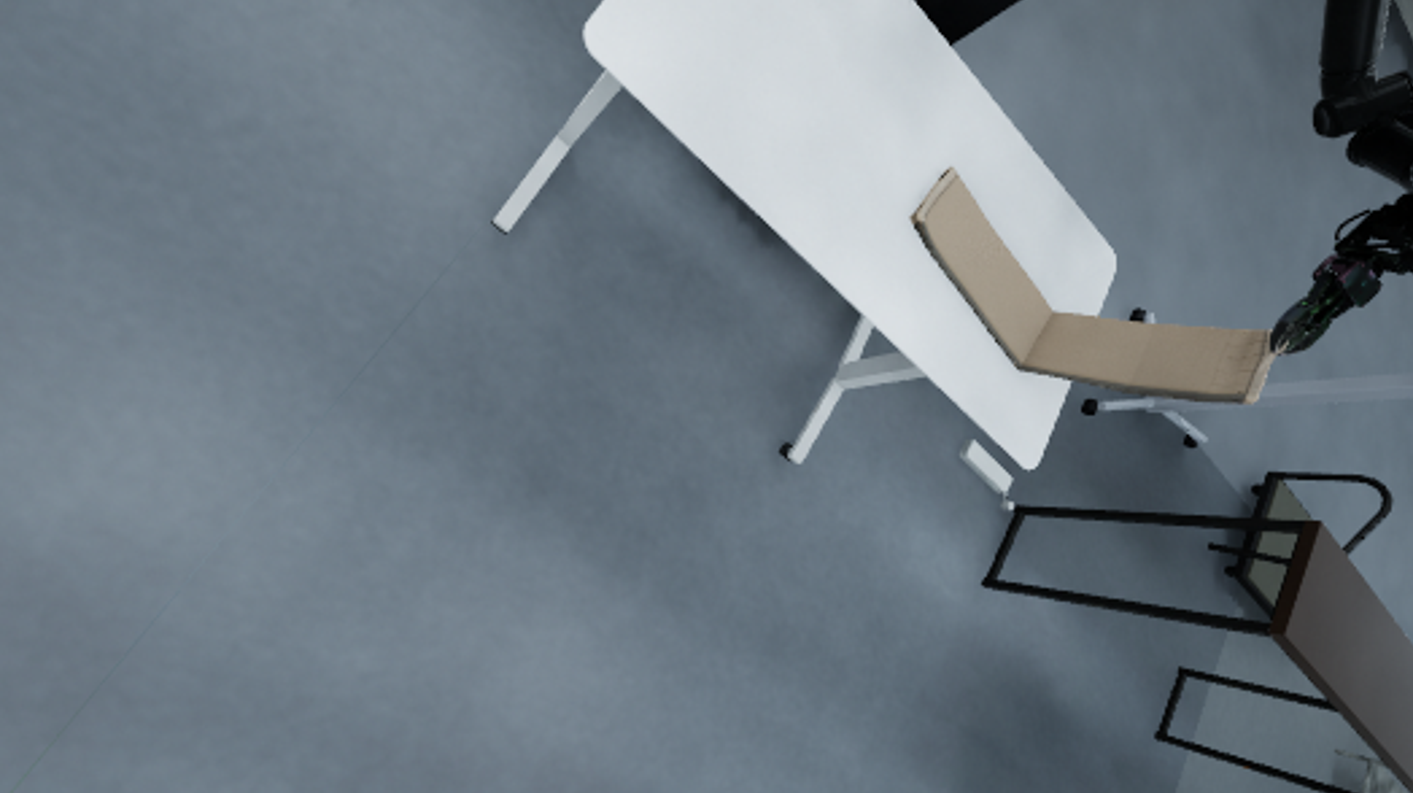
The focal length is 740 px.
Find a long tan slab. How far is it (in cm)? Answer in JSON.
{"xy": [1198, 370], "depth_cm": 134.0}
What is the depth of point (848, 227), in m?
1.322
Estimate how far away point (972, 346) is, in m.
1.464
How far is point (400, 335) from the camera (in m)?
1.706
